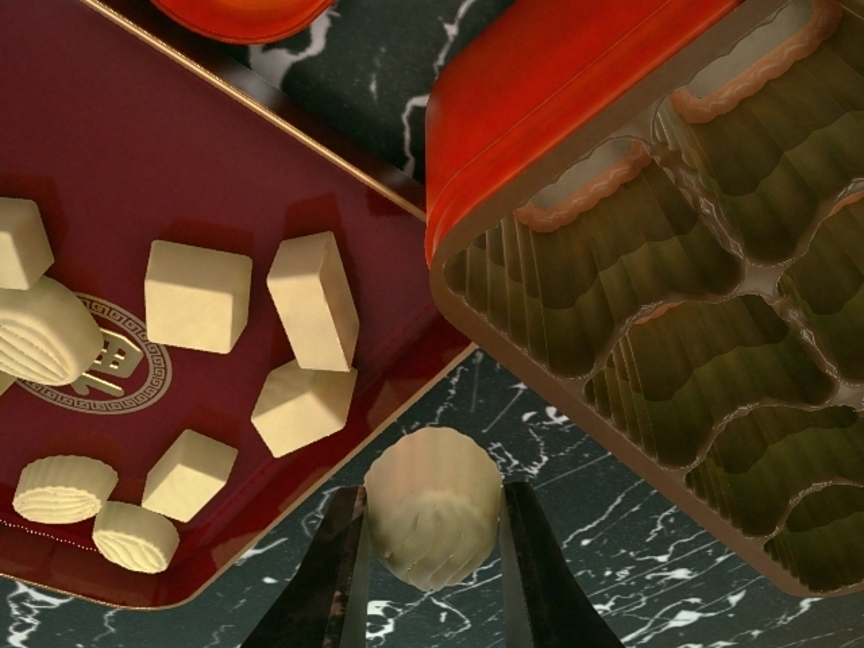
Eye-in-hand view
Q: Find the true width of the cream block located at x=192, y=309. Answer in m. No need to be exact.
A: 0.03
Q: Find the true width of the cream oval confection located at x=454, y=520. Answer in m. No need to be exact.
A: 0.03
Q: Could you estimate how far the cream rectangular block located at x=185, y=479 is from the camera in m? No need to be exact.
A: 0.24
Q: Guess how far the cream oval confection located at x=454, y=520 is from the lens. Answer in m. No need to be exact.
A: 0.12
Q: How far is the cream rectangular block located at x=185, y=479 to the cream block located at x=192, y=309 in m? No need to be exact.
A: 0.08
